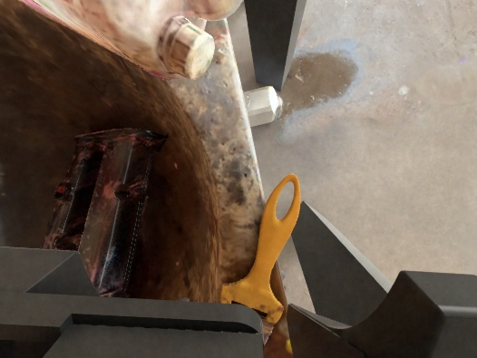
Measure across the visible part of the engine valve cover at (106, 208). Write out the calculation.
True size: about 17.4 cm
Opposite edges: (53, 195), (141, 217)
Size in pixels = sqrt((141 - 53)^2 + (217 - 195)^2) = 91 px
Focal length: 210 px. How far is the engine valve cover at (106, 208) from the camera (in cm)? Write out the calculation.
Depth = focal length * true size / size in pixels = 210 * 17.4 / 91 = 40.2 cm
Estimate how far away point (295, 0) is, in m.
0.494
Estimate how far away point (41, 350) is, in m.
0.034
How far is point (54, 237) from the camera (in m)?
0.385
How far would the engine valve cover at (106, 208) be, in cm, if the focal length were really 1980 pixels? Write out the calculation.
Depth = focal length * true size / size in pixels = 1980 * 17.4 / 91 = 378.6 cm
